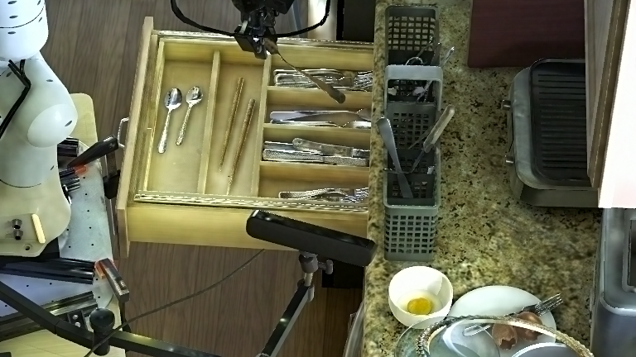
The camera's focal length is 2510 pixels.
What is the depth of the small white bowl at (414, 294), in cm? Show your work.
Real size ≈ 11.1 cm
Edges: (389, 302), (451, 284)
Size in the image = √((451 - 389)² + (302 - 284)²) = 65 px
Distance from the camera = focal length × real size / size in the image = 2510 × 11.1 / 65 = 428.6 cm
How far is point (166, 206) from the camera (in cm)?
445.1
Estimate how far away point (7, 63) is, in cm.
409.5
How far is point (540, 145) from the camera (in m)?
4.34
